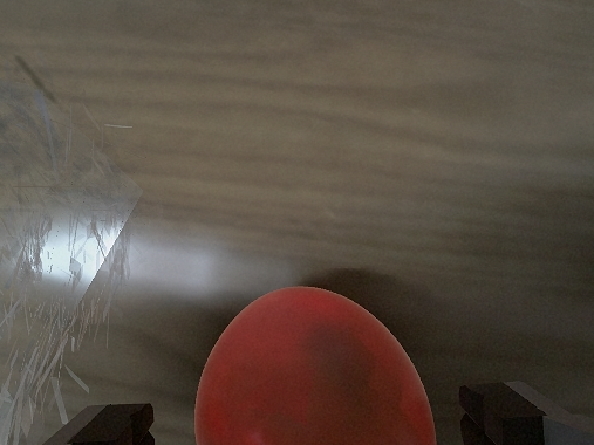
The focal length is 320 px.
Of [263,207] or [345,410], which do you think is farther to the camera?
[263,207]

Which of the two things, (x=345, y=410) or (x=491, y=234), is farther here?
(x=491, y=234)

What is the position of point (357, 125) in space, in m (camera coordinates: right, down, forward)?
(0.022, -0.034, 0.115)

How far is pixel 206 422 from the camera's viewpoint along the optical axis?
0.07 m

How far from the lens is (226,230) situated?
114mm

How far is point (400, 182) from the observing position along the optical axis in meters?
0.12

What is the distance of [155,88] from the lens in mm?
115

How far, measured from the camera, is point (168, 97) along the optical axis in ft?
0.38

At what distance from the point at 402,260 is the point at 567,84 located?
87mm

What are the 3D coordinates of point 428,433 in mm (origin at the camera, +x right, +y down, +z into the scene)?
(29, 46, 70)

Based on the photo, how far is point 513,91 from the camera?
0.379 ft

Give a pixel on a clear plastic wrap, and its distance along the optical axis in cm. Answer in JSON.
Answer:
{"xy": [43, 295], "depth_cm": 11.2}

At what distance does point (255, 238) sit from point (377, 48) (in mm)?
80

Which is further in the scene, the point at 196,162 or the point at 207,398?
the point at 196,162

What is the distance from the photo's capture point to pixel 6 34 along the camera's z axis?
114 millimetres

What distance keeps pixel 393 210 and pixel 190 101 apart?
0.268ft

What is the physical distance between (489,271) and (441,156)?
0.04m

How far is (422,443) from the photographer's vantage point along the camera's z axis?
2.66 inches
